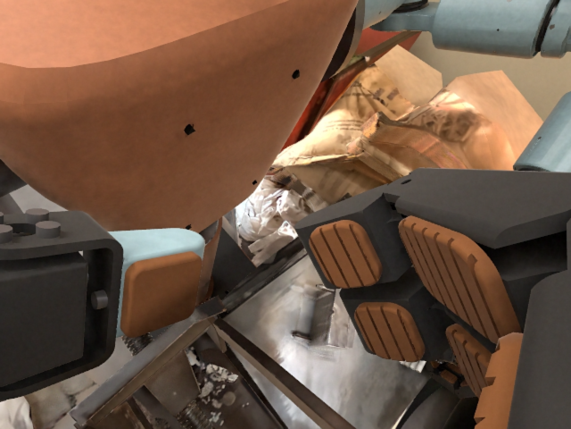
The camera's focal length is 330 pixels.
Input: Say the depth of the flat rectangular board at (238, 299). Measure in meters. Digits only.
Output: 0.57
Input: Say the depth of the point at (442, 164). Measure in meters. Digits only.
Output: 0.74
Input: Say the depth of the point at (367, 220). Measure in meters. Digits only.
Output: 0.07
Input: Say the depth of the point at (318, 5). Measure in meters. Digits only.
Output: 0.22
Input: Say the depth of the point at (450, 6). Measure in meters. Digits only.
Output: 0.42
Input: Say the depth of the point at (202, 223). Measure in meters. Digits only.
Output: 0.40
